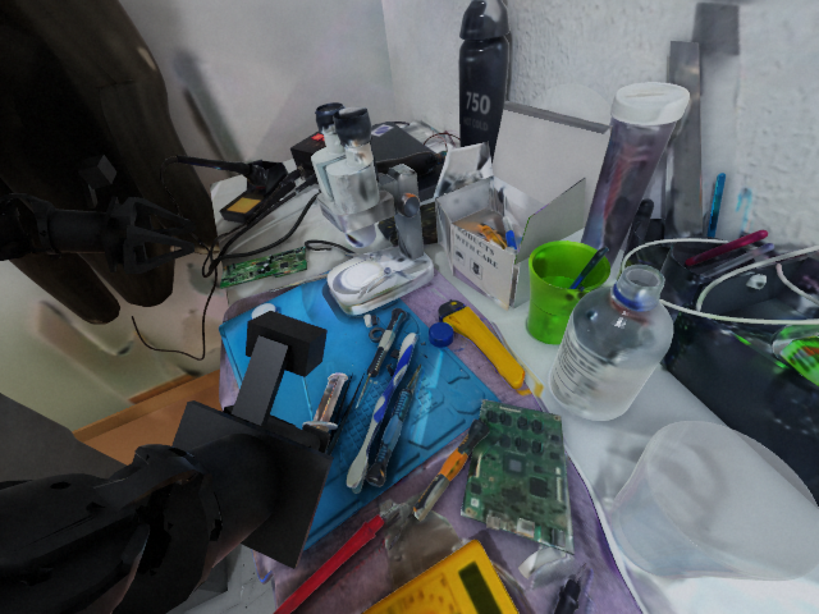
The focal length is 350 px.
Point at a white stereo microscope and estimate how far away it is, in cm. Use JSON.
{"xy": [352, 193], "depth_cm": 36.9}
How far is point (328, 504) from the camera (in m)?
0.317
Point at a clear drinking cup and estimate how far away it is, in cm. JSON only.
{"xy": [724, 514], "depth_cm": 23.9}
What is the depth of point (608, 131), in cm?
36.7
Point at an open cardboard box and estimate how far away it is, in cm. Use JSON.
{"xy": [530, 191], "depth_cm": 48.3}
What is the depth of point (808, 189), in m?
0.313
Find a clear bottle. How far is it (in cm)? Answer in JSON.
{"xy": [639, 335], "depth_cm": 26.1}
